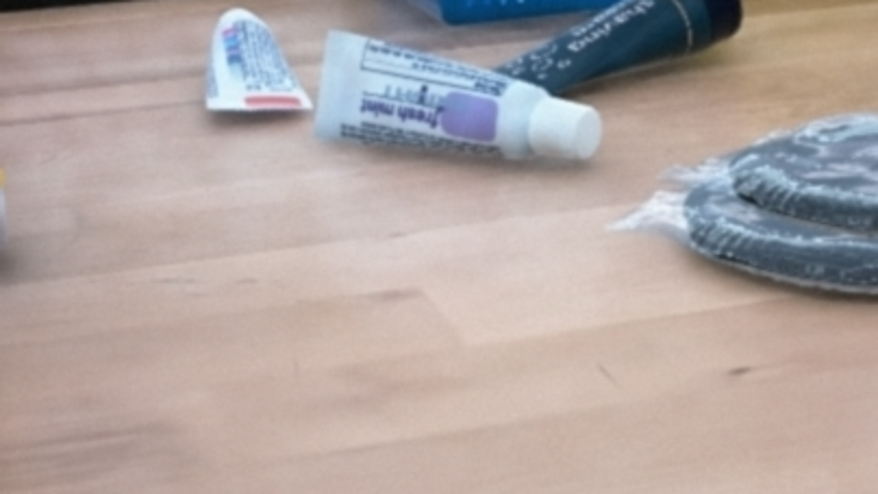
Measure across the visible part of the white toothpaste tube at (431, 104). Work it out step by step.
True size ≈ 2.7 cm
Edge pixels: (425, 147), (439, 58)
Size in pixels = √((439 − 425)² + (147 − 58)²) = 90 px
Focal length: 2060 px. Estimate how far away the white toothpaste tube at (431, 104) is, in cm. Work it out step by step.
Distance = focal length × true size ÷ size in pixels = 2060 × 2.7 ÷ 90 = 61.8 cm
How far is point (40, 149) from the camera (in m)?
0.66
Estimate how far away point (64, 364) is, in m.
0.46
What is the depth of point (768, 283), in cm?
48.5
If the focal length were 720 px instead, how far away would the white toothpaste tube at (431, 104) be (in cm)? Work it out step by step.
Distance = focal length × true size ÷ size in pixels = 720 × 2.7 ÷ 90 = 21.6 cm
